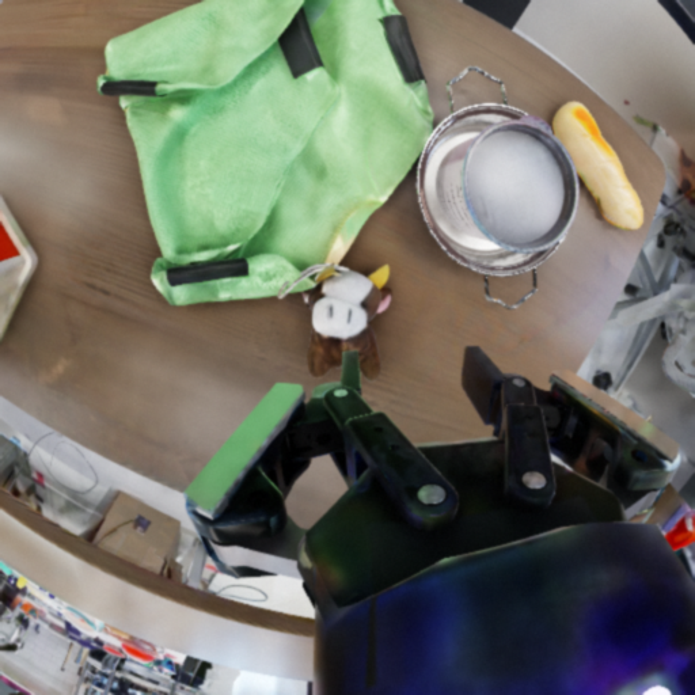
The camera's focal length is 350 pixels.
In camera coordinates, the silver pot at [443, 139] has a depth of 18.0 cm.
The straight-line distance between the silver pot at [443, 139] and the yellow bread roll toy at [606, 175] is 11.2 cm.
Looking through the camera, the yellow bread roll toy at [606, 175] is about 16.5 cm away.
Going straight from the green cloth at [239, 215] to the brown white plush toy at [345, 291] covers 8.0 cm.
From the lens, the brown white plush toy at [345, 291] is about 19.0 cm away.
Comparing how far the green cloth at [239, 215] and the point at [564, 486] are from the camera, the farther is the green cloth at [239, 215].
In this image, the point at [690, 154] is behind the point at [335, 2] by roughly 58.4 cm.
The point at [521, 2] appears at a camera distance of 48.0 cm.
